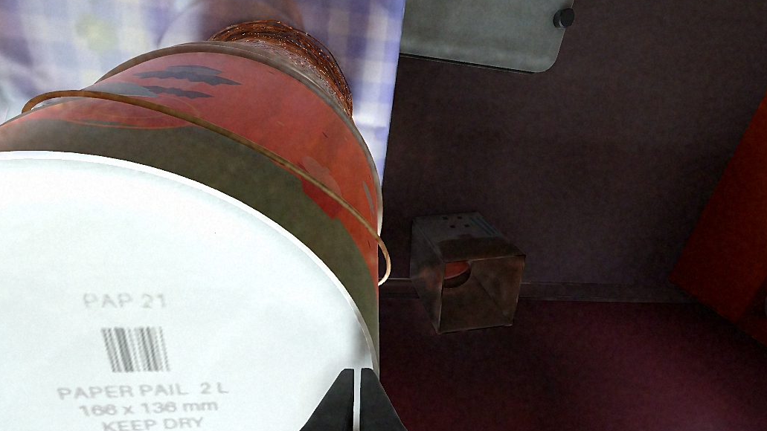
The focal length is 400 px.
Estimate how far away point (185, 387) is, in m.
0.11
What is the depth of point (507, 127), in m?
1.25
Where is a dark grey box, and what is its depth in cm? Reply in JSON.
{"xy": [495, 257], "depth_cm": 107.3}
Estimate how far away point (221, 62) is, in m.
0.16
